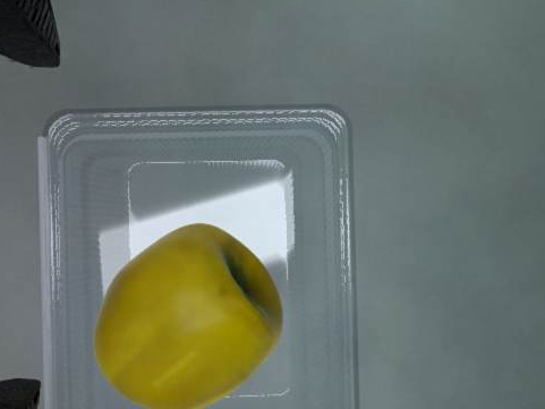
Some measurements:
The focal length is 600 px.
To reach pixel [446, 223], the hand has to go right.
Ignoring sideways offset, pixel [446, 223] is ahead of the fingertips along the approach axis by 238mm.
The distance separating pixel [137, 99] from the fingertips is 224mm.
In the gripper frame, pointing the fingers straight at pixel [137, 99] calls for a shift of 47mm to the left and 90mm up.
